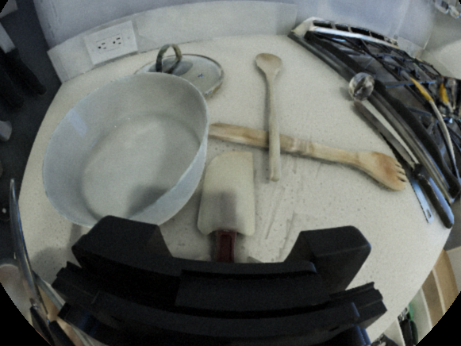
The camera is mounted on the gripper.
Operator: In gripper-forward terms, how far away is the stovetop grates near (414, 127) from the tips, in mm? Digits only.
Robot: 117
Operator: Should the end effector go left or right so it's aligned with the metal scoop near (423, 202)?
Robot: right
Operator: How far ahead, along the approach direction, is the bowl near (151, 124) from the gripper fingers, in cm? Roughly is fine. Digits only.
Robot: 12
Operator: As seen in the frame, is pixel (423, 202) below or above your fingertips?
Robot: Above.
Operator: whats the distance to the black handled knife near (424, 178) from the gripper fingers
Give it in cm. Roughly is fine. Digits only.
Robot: 30
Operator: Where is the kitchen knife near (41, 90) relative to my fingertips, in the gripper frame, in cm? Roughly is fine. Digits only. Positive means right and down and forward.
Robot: (-39, -18, 13)
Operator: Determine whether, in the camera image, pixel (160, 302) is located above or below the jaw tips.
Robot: Below.
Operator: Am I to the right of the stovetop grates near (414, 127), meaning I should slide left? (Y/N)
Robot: N.
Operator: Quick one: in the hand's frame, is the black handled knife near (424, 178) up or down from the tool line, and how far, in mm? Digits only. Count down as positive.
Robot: -34
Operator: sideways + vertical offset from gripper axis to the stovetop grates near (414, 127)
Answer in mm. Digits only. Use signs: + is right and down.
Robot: (324, -103)
